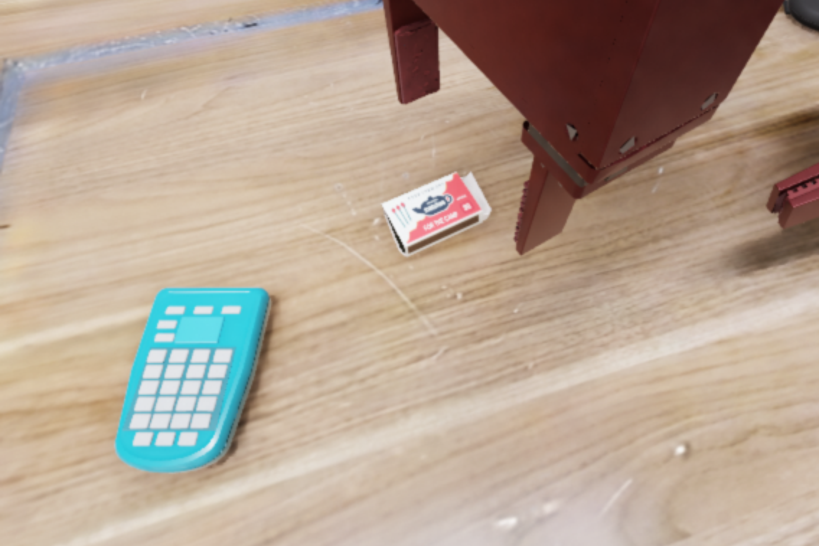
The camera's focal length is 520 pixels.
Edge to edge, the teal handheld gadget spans 6 centimeters.
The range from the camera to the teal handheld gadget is 26 centimeters.
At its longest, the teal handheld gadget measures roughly 9 centimeters.
